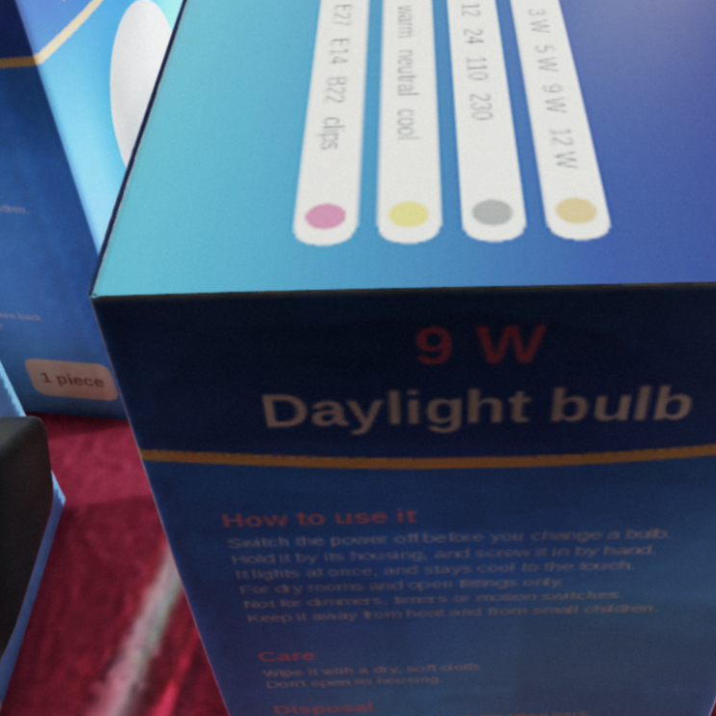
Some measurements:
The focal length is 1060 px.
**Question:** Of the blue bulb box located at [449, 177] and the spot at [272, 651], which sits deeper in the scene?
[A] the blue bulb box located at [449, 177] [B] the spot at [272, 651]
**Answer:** B

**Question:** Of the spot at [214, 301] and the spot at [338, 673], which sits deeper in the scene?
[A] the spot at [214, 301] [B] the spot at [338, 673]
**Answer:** B

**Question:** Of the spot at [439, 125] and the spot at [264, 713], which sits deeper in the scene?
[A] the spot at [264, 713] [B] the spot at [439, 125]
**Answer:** A

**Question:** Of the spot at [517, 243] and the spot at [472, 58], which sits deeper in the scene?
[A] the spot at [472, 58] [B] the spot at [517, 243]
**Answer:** A

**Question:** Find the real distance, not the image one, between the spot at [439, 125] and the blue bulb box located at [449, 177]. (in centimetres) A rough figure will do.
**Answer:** 1 centimetre

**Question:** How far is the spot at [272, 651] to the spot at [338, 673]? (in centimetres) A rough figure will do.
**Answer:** 1 centimetre

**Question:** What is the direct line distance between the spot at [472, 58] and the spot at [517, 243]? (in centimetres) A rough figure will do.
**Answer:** 3 centimetres

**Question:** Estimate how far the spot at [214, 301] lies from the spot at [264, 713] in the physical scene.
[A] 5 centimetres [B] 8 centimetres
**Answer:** B

